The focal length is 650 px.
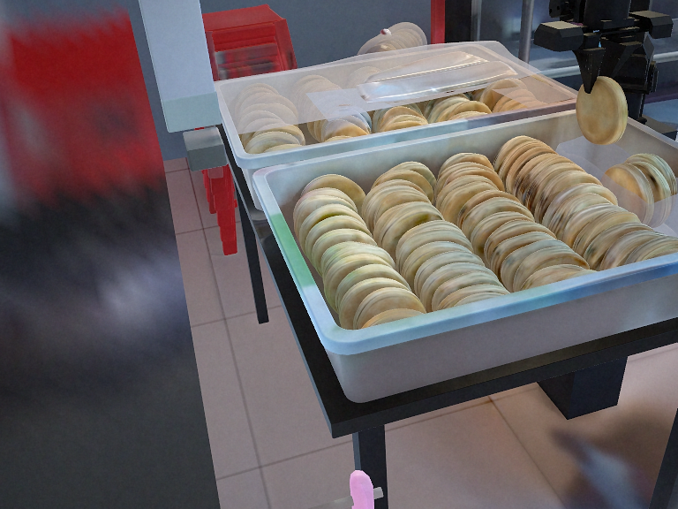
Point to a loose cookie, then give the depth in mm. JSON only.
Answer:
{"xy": [612, 117], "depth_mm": 901}

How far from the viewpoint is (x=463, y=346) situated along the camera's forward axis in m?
0.667

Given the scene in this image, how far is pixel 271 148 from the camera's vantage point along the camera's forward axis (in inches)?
42.55

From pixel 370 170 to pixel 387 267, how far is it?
27.4cm

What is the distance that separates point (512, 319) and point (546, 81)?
0.662m

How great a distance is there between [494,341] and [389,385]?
0.392ft

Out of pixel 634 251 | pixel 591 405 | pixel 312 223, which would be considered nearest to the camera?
pixel 634 251

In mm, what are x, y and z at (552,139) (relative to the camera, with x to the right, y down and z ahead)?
(341, -184, 1038)

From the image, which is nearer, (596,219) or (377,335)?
(377,335)

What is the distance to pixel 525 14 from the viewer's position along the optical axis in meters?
2.143

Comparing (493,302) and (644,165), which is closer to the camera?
(493,302)

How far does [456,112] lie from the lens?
112.9cm

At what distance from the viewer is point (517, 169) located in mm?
952

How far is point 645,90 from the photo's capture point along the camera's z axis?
119.2cm

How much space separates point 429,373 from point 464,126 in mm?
505

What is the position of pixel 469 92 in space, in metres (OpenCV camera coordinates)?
(0.242, -0.302, 1.206)

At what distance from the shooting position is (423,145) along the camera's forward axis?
0.978 meters

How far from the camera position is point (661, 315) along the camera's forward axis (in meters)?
0.740

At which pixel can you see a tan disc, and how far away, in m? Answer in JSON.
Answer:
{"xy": [594, 262], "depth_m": 0.766}
